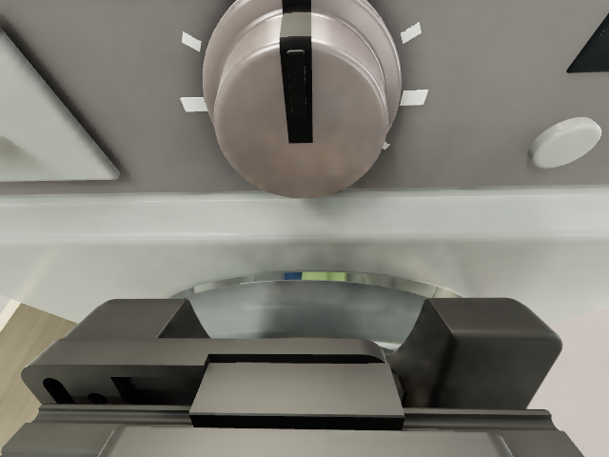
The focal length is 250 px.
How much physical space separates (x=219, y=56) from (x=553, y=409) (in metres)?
0.73

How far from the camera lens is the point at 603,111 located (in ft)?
0.23

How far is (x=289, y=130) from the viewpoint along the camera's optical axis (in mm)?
54

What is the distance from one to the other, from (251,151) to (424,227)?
2.81 inches

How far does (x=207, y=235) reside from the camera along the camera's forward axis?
9.8cm

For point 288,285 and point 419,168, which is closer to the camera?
point 419,168

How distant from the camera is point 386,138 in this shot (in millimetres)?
76

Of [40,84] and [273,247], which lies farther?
[273,247]

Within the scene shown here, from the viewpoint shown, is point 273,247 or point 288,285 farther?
point 288,285

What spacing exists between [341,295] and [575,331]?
0.73m

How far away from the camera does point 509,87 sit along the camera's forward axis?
0.06 m

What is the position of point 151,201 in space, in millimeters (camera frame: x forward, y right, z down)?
(103, -64, -11)

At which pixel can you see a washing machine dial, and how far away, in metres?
(282,108), 0.050 metres

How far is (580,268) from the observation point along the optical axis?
112 mm

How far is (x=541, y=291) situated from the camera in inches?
5.28

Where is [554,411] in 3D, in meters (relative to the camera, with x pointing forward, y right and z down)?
(0.460, 0.464, 0.340)

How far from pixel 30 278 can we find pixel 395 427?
0.18 metres

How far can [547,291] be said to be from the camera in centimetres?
13.4
